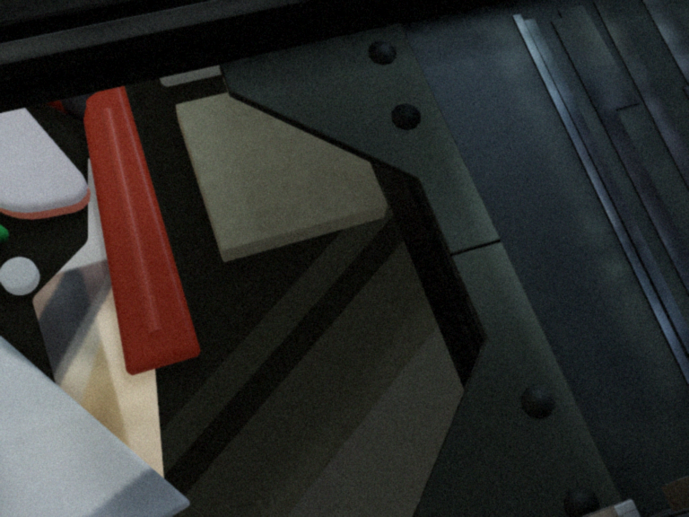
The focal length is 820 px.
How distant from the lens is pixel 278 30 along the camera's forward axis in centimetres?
23.8

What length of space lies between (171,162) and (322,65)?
0.129 meters

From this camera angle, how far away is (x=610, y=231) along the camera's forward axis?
0.226m

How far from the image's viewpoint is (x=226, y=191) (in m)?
0.330

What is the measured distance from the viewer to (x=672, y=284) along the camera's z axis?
22.1 centimetres

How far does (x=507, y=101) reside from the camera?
241 mm

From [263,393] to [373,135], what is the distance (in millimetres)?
153

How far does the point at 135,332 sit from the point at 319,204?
88 mm

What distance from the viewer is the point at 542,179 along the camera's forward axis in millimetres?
231

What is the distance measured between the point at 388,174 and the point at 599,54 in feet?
0.246

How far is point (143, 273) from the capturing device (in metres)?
0.314

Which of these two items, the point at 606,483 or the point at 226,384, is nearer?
the point at 606,483

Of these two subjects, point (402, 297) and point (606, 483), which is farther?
point (402, 297)

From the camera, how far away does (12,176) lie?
1.060 ft

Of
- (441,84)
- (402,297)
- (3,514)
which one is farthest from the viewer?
(402,297)

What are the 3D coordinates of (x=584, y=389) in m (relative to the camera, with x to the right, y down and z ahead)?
(0.060, 0.033, 0.206)

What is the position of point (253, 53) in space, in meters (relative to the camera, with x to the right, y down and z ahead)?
(-0.026, -0.059, 0.237)

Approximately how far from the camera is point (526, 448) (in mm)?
196

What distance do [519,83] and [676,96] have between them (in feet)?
0.158

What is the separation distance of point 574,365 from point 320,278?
6.17 inches

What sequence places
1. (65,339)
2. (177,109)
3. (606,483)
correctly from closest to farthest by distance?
(606,483)
(65,339)
(177,109)

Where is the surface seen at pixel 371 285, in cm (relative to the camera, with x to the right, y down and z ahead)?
(1.3, 1.3, 38.8)

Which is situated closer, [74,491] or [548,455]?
[548,455]
